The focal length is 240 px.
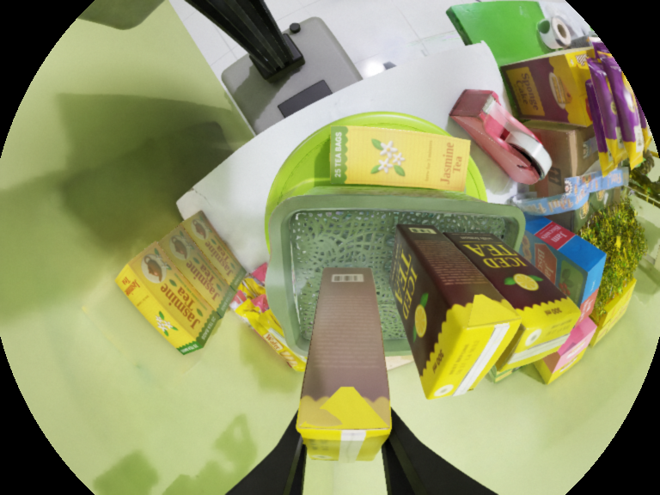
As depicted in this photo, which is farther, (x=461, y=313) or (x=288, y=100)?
(x=288, y=100)

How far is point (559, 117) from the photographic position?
0.643 ft

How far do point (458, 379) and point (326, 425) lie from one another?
0.245 ft

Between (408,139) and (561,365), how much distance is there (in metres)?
0.47

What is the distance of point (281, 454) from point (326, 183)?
260 mm

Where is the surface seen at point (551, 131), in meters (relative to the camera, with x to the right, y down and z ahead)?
(0.333, -0.174, 0.211)

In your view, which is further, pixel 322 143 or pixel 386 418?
pixel 322 143

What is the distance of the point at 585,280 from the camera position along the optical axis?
0.600ft

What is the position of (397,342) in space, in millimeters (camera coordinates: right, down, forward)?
(80, 112, 255)

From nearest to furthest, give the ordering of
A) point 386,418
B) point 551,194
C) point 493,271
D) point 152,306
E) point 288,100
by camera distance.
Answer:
point 386,418
point 493,271
point 152,306
point 551,194
point 288,100

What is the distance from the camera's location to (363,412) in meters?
0.08

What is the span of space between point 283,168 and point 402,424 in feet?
0.87

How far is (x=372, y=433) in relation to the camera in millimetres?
70

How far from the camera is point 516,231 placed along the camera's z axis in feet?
0.59

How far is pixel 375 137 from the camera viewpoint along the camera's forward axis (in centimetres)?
19.2

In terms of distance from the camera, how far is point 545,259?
0.28 metres

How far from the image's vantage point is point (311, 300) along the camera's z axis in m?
0.23

